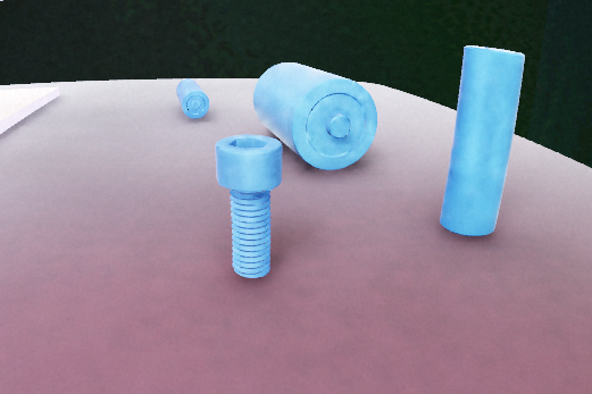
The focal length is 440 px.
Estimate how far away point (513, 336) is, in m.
0.071
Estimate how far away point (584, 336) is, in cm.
6.9
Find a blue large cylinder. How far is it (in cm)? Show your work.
Pixel: (324, 115)
Opposite edges: (299, 156), (327, 72)
Span in pixels = √((327 - 299)² + (156 - 72)²) = 89 px
Physical span ≈ 3.1 cm
Distance = focal length · physical span / span in pixels = 440 · 3.1 / 89 = 15.3 cm
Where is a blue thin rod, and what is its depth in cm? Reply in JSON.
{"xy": [194, 106], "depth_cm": 21.6}
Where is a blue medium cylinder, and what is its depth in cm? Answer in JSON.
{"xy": [489, 112], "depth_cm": 10.0}
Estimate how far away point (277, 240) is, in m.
0.104
